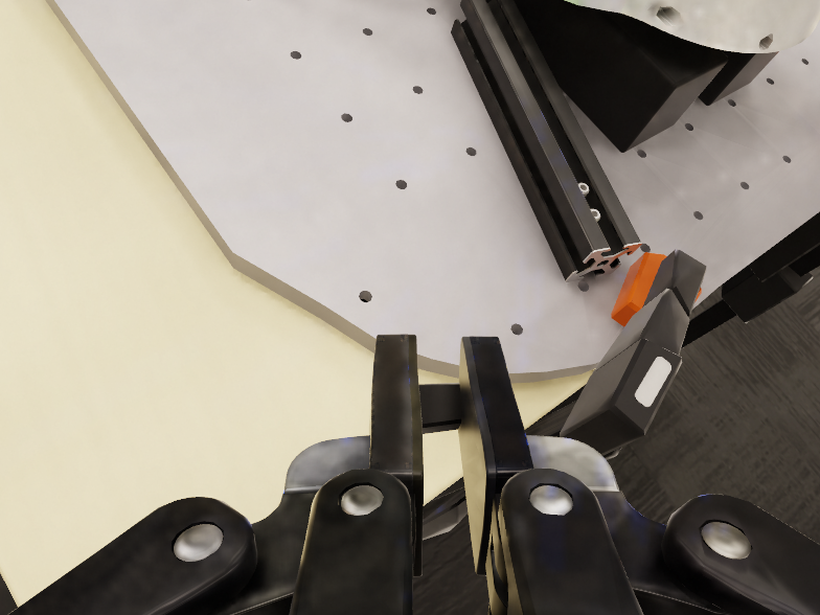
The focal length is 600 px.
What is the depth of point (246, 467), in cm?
21.1
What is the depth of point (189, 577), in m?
0.06
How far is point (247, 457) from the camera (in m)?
0.21
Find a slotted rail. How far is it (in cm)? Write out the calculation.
Pixel: (530, 99)
Edge pixels: (504, 148), (574, 115)
Apparent size = √((574 − 504)² + (148 − 115)²) = 77 px
Physical size ≈ 3.4 cm
Depth = focal length × physical size ÷ apparent size = 600 × 3.4 ÷ 77 = 26.5 cm
